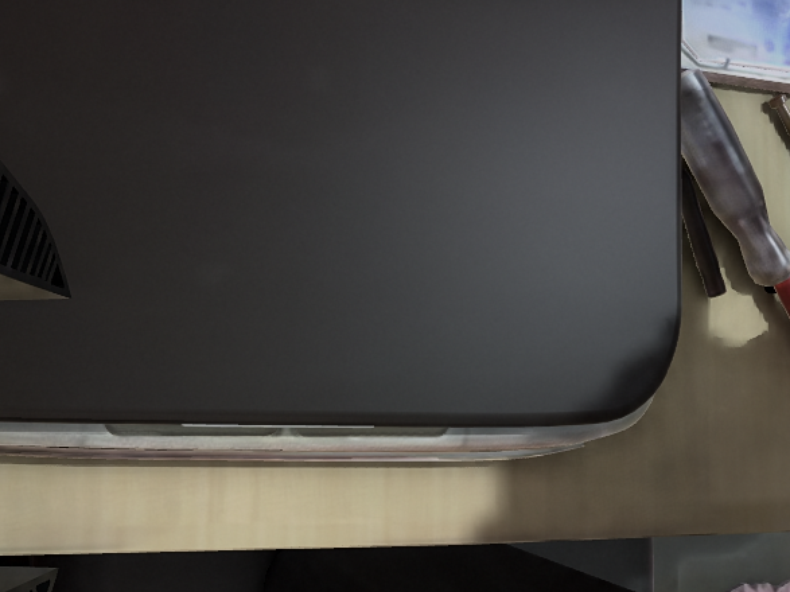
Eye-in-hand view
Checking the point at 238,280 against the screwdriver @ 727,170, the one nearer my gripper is the point at 238,280.
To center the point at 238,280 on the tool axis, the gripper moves 0.03 metres to the right and 0.04 metres up.
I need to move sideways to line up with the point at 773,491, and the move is 0.21 metres to the right.
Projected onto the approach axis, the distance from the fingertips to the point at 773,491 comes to 0.19 metres.
